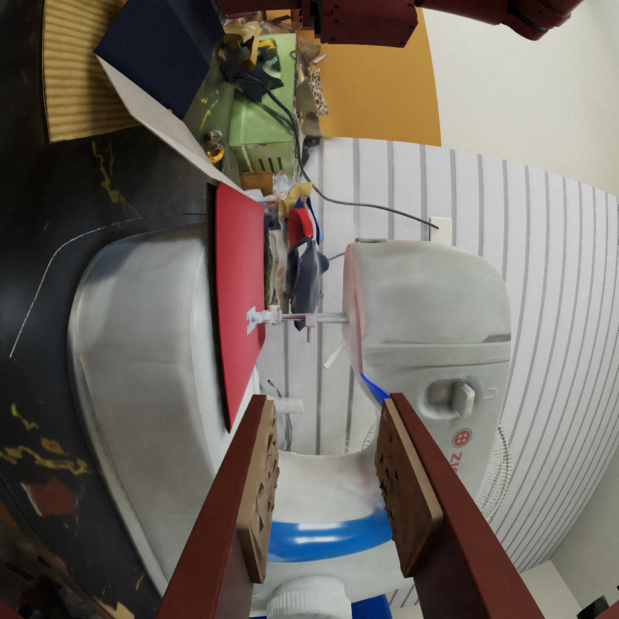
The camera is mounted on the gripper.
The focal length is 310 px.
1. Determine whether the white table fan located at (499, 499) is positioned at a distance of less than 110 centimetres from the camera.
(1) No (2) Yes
(2)
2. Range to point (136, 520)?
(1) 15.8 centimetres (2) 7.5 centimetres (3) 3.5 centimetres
(1)
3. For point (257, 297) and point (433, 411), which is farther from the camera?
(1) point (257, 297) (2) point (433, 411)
(1)
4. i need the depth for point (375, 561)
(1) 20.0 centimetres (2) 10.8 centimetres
(1)
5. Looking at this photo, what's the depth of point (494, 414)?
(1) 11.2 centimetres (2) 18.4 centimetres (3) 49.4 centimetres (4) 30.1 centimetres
(2)
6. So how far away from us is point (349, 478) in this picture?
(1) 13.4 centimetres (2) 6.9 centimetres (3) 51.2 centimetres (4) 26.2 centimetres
(4)
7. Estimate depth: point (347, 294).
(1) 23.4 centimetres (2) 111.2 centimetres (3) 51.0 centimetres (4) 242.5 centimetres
(1)
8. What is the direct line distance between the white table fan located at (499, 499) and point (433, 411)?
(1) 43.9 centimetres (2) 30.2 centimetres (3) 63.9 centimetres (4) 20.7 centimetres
(3)
